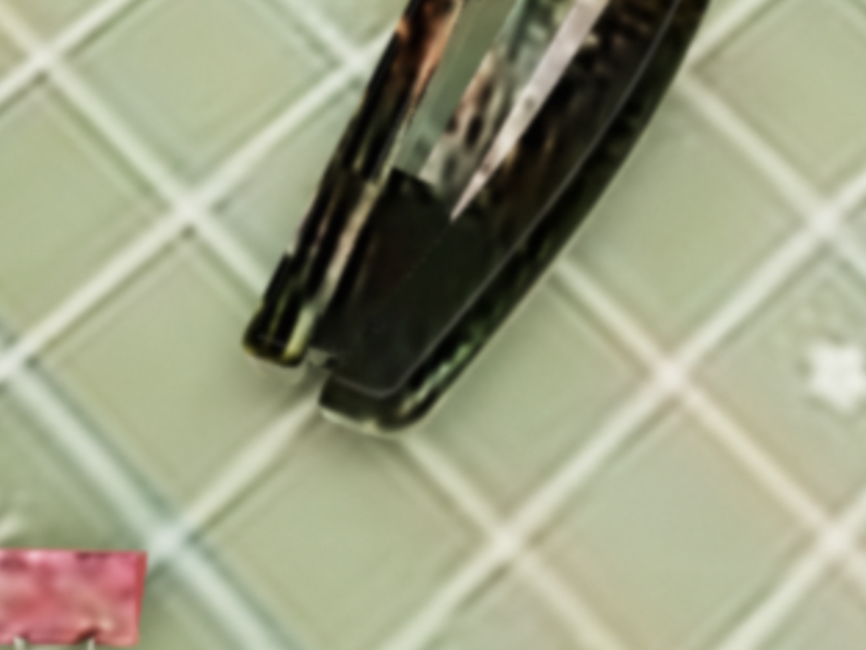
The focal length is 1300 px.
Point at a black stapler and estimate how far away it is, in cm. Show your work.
Position in the image: (397, 313)
Edges: (357, 107), (589, 223)
Apparent size = √((589 - 357)² + (223 - 107)²) = 259 px
Real size ≈ 5.1 cm
Depth = focal length · real size / apparent size = 1300 · 5.1 / 259 = 25.6 cm
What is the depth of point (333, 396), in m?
0.243
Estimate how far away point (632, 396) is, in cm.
27.4
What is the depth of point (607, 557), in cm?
26.5
